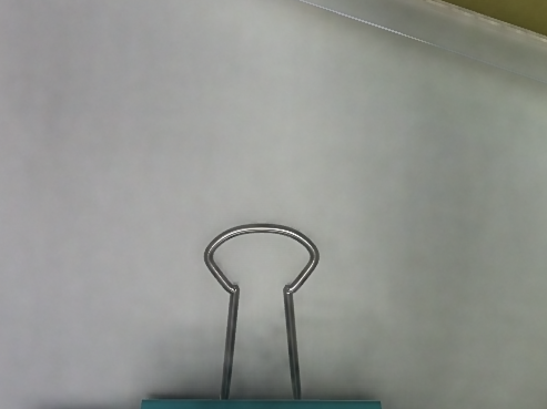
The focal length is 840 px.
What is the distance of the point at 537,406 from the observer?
0.18 m

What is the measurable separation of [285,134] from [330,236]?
0.075 ft

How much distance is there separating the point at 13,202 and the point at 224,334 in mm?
51

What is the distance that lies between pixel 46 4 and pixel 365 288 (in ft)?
0.28

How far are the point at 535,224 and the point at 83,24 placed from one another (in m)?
0.10

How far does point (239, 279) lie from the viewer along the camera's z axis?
173 mm

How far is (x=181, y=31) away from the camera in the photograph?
16.1cm

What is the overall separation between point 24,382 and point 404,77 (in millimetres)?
101

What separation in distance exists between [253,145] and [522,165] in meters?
0.05

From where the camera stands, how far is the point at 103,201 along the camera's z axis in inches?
6.64

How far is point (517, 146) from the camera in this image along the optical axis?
6.62 inches

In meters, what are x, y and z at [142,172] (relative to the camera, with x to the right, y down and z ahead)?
(-0.026, -0.006, 0.167)

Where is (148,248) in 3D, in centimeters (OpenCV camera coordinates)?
(-2.6, 0.9, 17.1)

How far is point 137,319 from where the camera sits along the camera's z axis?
0.17m

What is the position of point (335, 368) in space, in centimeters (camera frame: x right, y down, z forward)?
(1.3, 3.5, 17.8)

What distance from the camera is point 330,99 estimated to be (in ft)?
0.54

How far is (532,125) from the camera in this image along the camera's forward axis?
167 millimetres

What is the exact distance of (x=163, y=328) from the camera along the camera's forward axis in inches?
6.89
